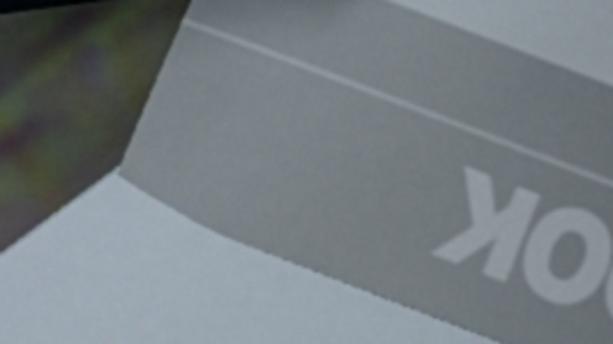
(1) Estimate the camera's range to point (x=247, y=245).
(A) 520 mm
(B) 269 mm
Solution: A
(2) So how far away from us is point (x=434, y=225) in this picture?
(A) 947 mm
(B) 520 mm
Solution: B
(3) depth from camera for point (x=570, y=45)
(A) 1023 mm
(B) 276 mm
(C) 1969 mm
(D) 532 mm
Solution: D
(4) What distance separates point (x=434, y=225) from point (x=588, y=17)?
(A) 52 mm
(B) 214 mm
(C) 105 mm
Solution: A
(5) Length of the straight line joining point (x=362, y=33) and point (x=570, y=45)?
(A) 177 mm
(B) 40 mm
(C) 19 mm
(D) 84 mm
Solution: B
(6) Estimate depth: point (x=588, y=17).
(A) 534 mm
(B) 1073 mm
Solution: A
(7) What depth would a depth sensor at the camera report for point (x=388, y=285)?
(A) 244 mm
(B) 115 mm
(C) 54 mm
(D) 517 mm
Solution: D
